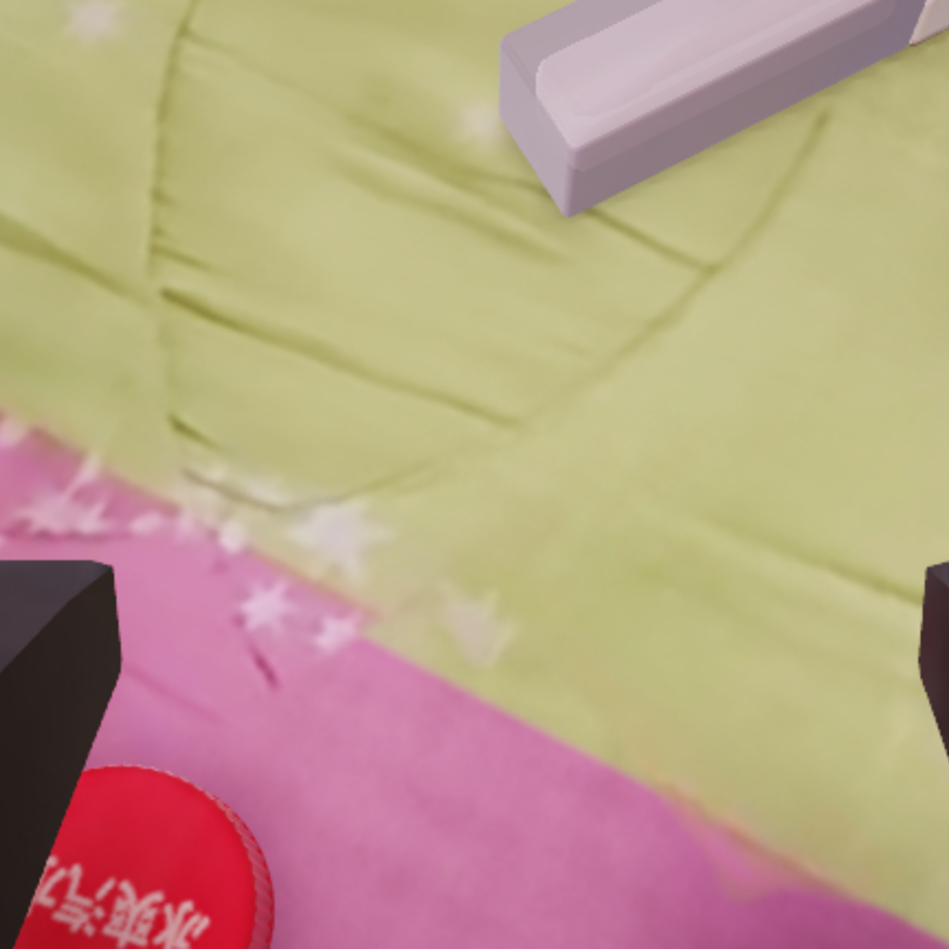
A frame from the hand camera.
How far to the left or right of where the gripper is pointing is the surface at 97,857? Roughly is fine.
4 centimetres left.
How much more forward travel do the fingers need to be level with the surface at 925,38? Roughly is fine.
12 centimetres.
tcp to the surface at 106,857 along the approach axis, how far
Roughly is fine.
4 centimetres.
How much reach is still needed along the approach axis to get level with the surface at 97,857? Roughly is fine.
4 centimetres.
quick check: the surface at 925,38 left or right of the tool tip
Right.
